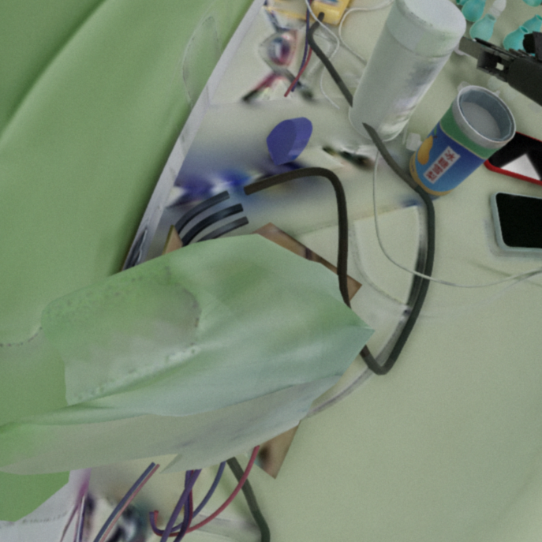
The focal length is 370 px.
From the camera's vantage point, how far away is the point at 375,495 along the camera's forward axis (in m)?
0.305

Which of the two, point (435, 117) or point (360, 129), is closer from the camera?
point (360, 129)

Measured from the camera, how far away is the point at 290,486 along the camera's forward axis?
0.305 metres

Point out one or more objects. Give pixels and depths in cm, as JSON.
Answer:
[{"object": "white cased phone", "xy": [532, 219], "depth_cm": 37.4}, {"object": "colourful can", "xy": [438, 162], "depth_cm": 32.9}, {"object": "translucent plastic bag", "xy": [263, 325], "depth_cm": 13.6}]

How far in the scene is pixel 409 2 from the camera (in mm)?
230

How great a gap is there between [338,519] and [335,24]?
594 mm

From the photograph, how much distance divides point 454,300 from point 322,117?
0.817 ft

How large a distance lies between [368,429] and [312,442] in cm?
5.3

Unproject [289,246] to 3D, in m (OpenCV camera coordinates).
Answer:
(0.015, -0.021, 0.316)

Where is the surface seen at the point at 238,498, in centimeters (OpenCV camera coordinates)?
(-3.5, 20.7, 30.0)

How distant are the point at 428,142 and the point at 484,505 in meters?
0.395

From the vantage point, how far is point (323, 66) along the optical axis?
415 mm

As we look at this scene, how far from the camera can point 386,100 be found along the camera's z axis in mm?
321

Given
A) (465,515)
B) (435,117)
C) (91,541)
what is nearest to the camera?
(91,541)

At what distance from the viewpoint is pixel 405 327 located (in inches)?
13.34

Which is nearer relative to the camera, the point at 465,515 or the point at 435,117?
the point at 465,515

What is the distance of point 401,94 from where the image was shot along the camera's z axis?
30.6 centimetres

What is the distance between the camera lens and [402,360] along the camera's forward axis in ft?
1.107
